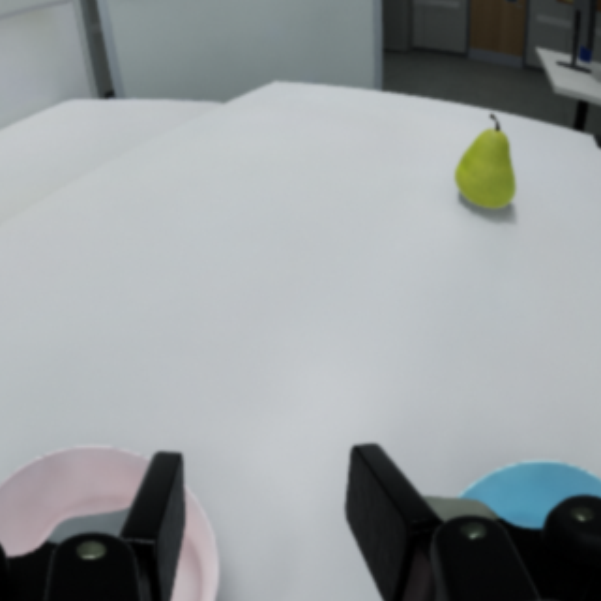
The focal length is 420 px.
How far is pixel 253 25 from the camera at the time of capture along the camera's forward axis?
1.142 metres

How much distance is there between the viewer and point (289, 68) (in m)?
1.269

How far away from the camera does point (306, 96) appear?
79.5cm

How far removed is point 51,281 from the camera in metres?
0.346

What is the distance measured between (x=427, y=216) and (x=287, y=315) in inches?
8.09

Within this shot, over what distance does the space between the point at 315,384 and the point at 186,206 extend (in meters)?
0.275

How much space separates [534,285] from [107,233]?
42.8cm

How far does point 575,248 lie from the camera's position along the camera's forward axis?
378 mm

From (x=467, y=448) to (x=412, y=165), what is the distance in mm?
395

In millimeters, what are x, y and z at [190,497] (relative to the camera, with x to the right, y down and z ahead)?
(-45, 87, 164)

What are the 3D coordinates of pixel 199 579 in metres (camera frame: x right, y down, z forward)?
(-0.042, 0.137, 0.167)

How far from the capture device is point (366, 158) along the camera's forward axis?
1.766 ft

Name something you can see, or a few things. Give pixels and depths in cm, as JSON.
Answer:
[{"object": "green pear", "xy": [483, 160], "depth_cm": 39.6}]

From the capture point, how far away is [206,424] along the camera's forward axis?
0.802ft

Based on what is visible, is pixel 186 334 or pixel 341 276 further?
pixel 341 276

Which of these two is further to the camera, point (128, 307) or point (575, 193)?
point (575, 193)

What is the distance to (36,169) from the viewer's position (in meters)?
0.571

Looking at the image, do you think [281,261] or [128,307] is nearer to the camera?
[128,307]
